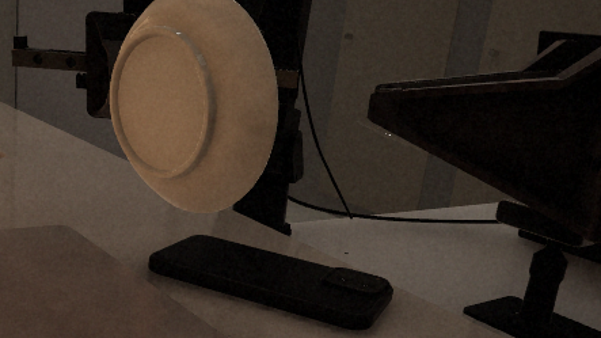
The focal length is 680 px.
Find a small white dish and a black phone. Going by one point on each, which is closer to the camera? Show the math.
Small white dish: at (193, 87), depth ≈ 27.6 cm
Black phone: at (259, 277), depth ≈ 45.8 cm
Depths: 27.6 < 45.8
Closer: small white dish
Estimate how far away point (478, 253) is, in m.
0.805
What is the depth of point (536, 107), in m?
0.223
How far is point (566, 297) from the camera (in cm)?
68.6
